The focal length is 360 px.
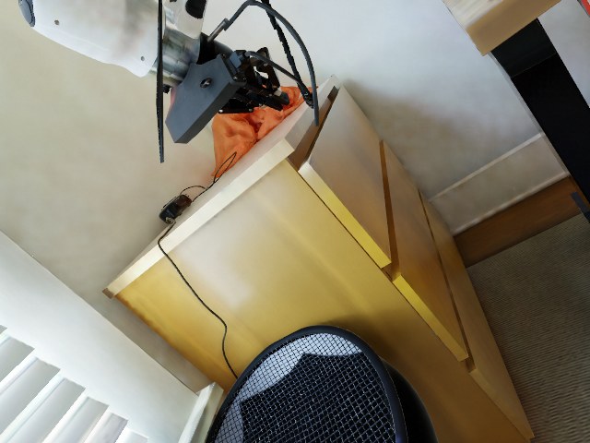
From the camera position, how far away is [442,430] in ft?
2.31

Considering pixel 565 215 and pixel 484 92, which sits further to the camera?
pixel 484 92

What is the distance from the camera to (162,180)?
1.03 metres

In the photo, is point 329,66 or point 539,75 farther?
point 329,66

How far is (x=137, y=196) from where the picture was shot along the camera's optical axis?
0.93 metres

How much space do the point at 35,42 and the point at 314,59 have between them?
2.632 feet

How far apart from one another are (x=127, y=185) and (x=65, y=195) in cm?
16.7

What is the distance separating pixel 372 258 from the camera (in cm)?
55.1

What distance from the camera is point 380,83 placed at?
122.7 cm

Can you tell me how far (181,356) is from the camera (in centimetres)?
76.9

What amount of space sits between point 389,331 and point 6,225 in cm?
69.6

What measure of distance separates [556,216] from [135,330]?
1.22 m

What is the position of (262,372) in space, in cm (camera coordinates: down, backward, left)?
(27.5, -65.8, 6.0)

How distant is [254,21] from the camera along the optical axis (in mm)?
1209

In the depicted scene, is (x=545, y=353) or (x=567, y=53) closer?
(x=545, y=353)

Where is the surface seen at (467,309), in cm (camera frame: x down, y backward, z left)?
(20.1, -82.5, -39.5)

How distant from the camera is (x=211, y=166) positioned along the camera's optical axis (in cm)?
128.1

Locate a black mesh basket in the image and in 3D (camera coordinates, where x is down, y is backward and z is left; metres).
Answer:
(402,413), at (0.231, -0.434, -0.129)

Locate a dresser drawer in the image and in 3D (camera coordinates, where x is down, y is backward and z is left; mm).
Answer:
[351, 180], at (-71, -628, -99)
